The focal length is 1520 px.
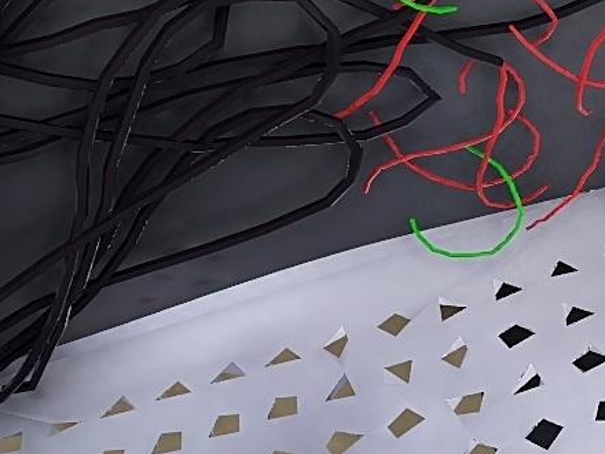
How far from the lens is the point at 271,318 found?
0.504 m

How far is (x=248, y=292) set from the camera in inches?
20.24

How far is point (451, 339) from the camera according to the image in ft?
1.531

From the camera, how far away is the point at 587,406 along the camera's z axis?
0.424 meters

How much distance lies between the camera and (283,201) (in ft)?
1.562

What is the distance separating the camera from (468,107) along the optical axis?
1.482 feet

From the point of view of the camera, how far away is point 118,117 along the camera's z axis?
1.393 feet

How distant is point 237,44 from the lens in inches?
16.75

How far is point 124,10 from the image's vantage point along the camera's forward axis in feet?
1.357
